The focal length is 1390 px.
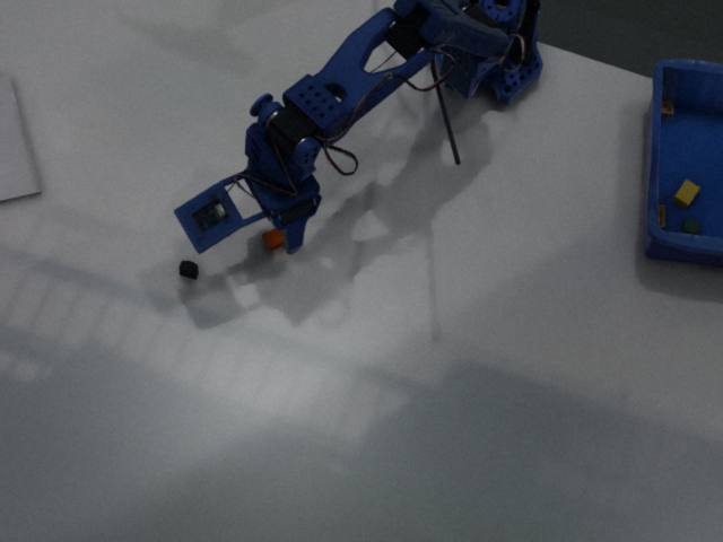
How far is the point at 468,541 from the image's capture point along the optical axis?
1.20 metres

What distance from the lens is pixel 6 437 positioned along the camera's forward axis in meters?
1.21

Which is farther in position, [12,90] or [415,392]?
[12,90]

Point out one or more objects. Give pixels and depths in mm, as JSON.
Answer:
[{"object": "yellow toy brick", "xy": [690, 188], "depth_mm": 1348}]

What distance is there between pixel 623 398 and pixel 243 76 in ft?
1.59

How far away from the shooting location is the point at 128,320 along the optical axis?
4.148 feet

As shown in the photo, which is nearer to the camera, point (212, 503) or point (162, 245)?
point (212, 503)

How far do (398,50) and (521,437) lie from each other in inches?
14.11

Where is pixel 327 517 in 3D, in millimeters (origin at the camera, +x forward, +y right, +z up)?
(1198, -30, -212)

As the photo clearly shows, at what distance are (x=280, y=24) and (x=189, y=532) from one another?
52.9 centimetres

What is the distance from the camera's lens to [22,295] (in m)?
1.27

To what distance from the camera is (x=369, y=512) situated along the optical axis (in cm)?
120.3

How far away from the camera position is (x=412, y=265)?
1.31m

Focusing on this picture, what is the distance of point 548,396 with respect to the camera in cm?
125.9

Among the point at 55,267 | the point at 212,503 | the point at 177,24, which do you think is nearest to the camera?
the point at 212,503

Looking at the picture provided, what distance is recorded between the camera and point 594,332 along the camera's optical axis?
1289mm

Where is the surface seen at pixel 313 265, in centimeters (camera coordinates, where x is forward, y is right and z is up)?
(130.0, -4.5, 0.5)

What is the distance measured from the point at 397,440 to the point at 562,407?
0.15 metres
